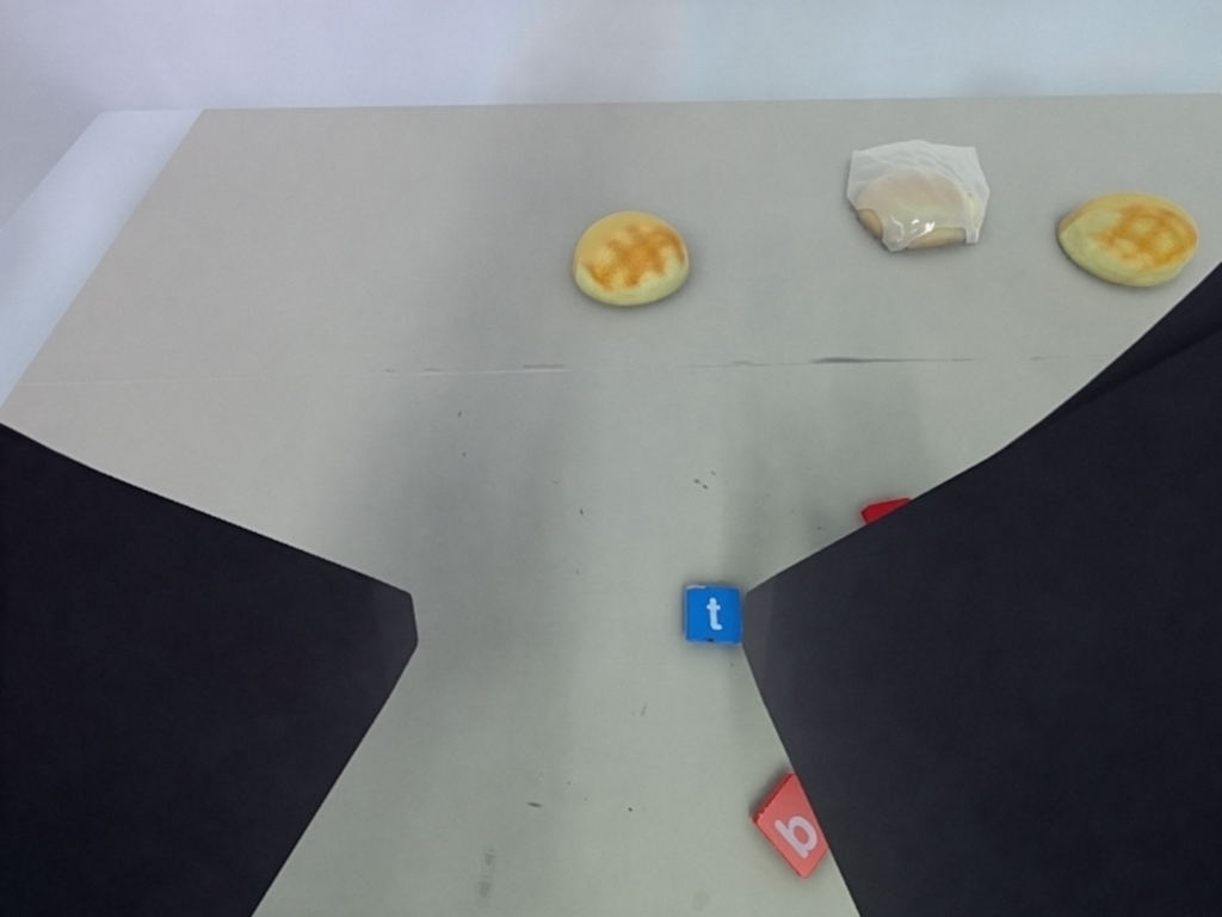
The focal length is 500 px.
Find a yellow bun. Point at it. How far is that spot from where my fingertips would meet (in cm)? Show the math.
Where the fingertips would meet: at (578, 616), depth: about 9.6 cm
Yellow bun: at (1106, 246), depth: about 42.4 cm
Ahead = object depth - fingertip depth = 42.4 - 9.6 = 32.8 cm
Right of the fingertips: about 42.7 cm
Down from the fingertips: about -21.0 cm
Total distance = sqrt(ahead^2 + right^2 + down^2) = sqrt(32.8^2 + 42.7^2 + (-21.0)^2) = 57.8 cm
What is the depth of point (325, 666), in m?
0.067
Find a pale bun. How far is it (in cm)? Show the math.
Pixel: (896, 208)
Opposite edges: (852, 203), (987, 185)
Size in the image = sqrt((987 - 852)^2 + (203 - 185)^2) = 136 px
True size: about 13.0 cm
Distance = focal length * true size / size in the image = 500 * 13.0 / 136 = 47.8 cm
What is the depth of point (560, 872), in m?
0.247
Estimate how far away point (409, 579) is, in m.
0.317
